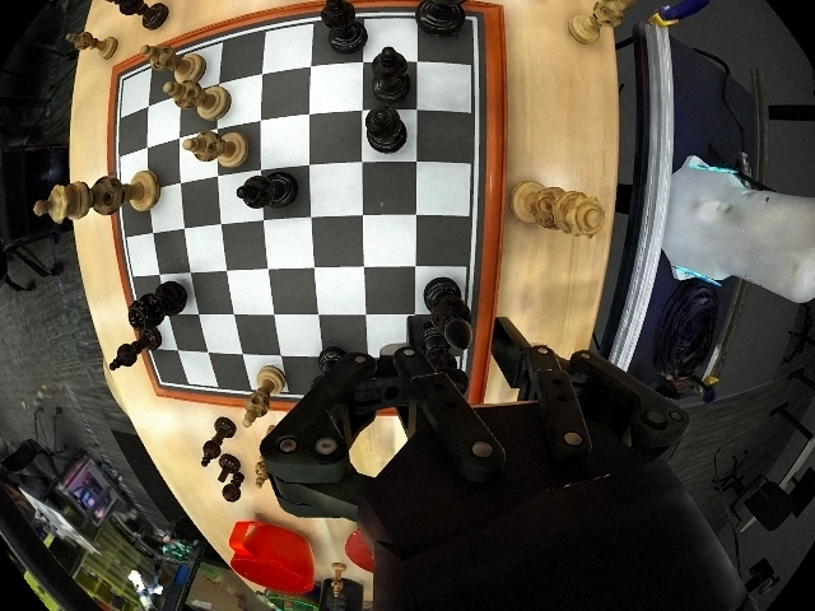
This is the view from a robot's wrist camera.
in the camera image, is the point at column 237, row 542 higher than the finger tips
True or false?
false
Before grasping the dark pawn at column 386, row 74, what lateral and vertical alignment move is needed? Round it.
left by 4 cm; up by 14 cm
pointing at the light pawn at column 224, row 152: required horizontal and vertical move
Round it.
left by 15 cm; up by 11 cm
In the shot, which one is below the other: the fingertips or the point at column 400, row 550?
the point at column 400, row 550
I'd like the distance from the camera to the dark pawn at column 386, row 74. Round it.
16 cm
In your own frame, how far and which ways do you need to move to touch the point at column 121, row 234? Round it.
left by 30 cm; up by 6 cm; forward by 9 cm
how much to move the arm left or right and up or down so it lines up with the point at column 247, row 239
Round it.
left by 15 cm; up by 4 cm
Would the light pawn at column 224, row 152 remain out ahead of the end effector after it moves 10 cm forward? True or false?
false
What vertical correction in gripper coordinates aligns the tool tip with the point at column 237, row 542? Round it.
down by 36 cm
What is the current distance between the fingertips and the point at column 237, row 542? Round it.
45 cm
